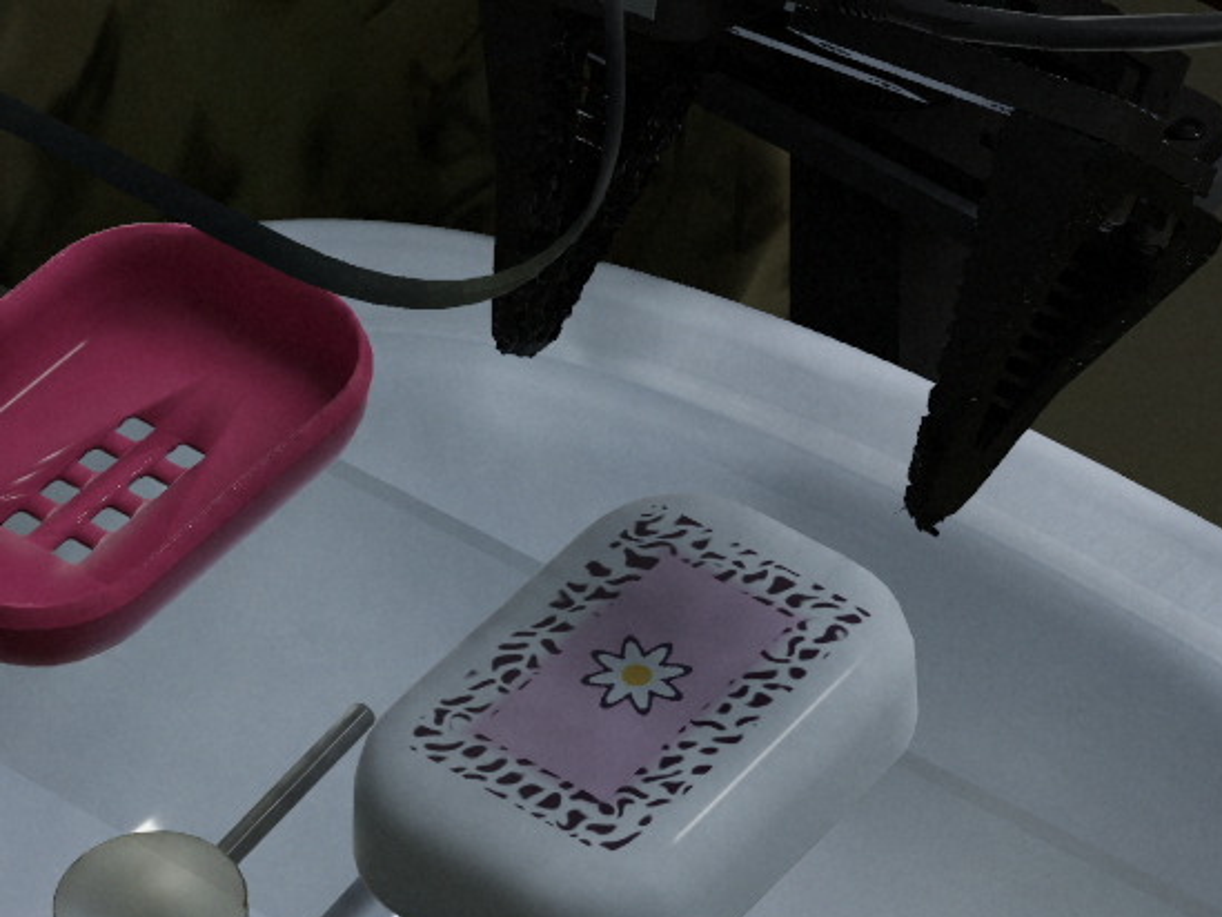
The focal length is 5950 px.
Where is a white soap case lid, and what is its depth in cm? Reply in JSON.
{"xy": [675, 786], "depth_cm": 115.2}
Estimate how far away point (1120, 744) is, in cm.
158.6
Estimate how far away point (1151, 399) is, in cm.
279.8
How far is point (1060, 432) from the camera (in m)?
2.78
